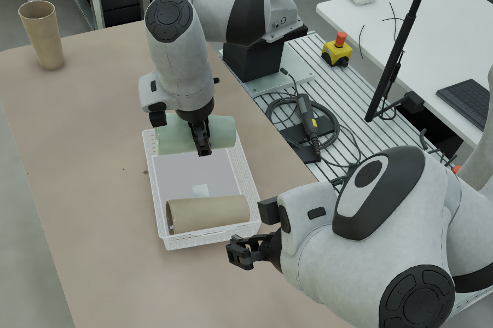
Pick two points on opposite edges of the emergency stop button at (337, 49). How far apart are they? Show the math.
Actual span ≈ 10.0 cm
Edges: (323, 45), (351, 53)
Apparent span = √((351 - 323)² + (53 - 45)²) = 29 px
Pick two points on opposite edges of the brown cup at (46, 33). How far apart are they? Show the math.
Actual span ≈ 7.7 cm
Edges: (30, 40), (58, 28)
Apparent span = √((58 - 30)² + (40 - 28)²) = 30 px
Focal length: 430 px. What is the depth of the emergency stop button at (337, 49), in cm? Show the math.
Distance from the camera = focal length · actual span / apparent span = 430 · 10.0 / 29 = 148.3 cm
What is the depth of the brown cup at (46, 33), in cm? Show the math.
Distance from the camera = focal length · actual span / apparent span = 430 · 7.7 / 30 = 110.4 cm
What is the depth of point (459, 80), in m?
1.45
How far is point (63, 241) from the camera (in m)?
0.88
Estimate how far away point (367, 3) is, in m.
1.71
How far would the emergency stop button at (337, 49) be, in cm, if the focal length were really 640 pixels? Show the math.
Distance from the camera = focal length · actual span / apparent span = 640 · 10.0 / 29 = 220.7 cm
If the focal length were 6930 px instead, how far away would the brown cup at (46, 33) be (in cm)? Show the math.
Distance from the camera = focal length · actual span / apparent span = 6930 · 7.7 / 30 = 1778.7 cm
